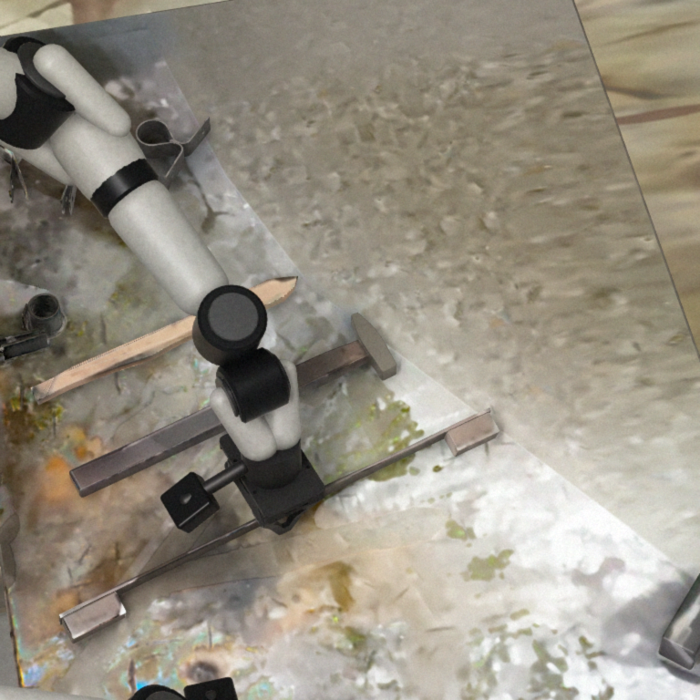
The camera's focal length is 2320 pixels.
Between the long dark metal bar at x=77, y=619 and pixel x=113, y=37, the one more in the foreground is the long dark metal bar at x=77, y=619.
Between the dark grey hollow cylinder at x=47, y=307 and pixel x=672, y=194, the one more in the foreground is the dark grey hollow cylinder at x=47, y=307.
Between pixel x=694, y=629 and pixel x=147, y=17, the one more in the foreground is pixel x=694, y=629.
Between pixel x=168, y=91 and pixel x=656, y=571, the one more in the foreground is pixel x=656, y=571.
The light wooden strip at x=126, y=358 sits 240 centimetres from the camera.
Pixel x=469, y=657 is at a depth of 222 centimetres.
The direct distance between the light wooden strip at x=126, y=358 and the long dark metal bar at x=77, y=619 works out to 31 centimetres.
